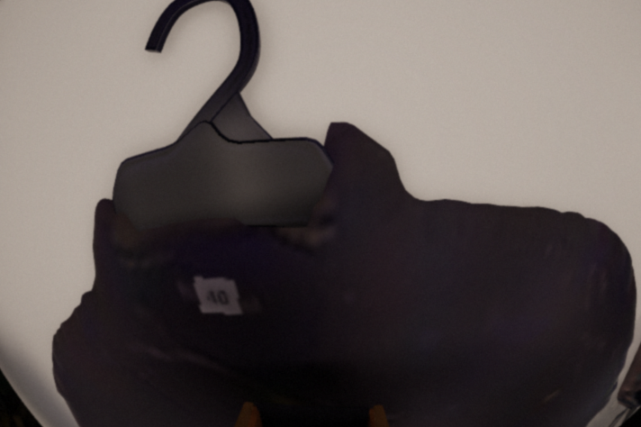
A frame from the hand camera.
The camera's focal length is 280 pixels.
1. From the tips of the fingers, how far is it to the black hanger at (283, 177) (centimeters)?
10.7cm
